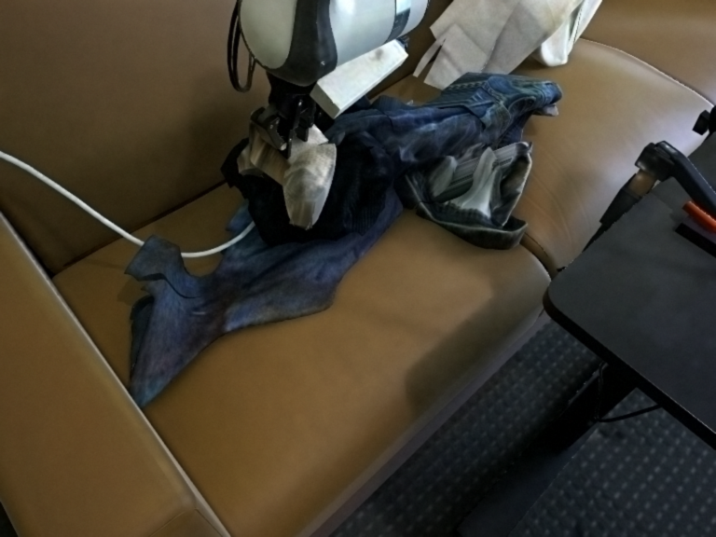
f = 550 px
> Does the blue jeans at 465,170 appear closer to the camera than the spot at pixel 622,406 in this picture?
Yes
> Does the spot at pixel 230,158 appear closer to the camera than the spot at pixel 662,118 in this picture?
Yes
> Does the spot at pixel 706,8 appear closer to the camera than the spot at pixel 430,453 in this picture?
No
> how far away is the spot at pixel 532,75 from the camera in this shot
1045 millimeters
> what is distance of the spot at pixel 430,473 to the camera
1075 millimeters
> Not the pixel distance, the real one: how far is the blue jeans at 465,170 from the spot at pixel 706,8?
983 millimeters
